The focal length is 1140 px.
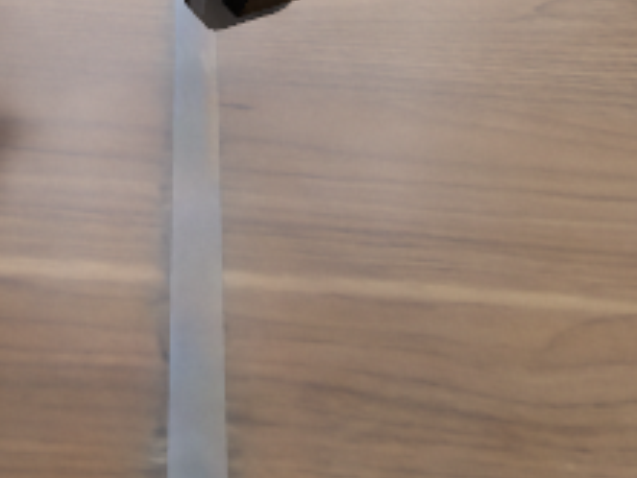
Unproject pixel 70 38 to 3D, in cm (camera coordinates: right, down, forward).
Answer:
(-9.5, -7.7, 42.5)

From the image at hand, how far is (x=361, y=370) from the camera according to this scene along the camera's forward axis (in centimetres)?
34.5

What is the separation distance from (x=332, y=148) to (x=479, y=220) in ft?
0.18

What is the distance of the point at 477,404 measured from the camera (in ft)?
1.13

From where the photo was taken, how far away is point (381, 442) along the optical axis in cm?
32.9

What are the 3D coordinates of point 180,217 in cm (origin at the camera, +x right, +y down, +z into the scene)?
(-4.5, -0.7, 37.2)

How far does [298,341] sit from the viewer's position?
347 millimetres

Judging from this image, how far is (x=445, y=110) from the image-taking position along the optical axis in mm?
432

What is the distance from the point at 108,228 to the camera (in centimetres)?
36.3

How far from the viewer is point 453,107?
0.43 meters

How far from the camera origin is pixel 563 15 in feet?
1.59

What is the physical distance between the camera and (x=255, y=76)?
427 millimetres

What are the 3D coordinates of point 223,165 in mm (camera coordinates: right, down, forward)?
(-33, -25, 392)
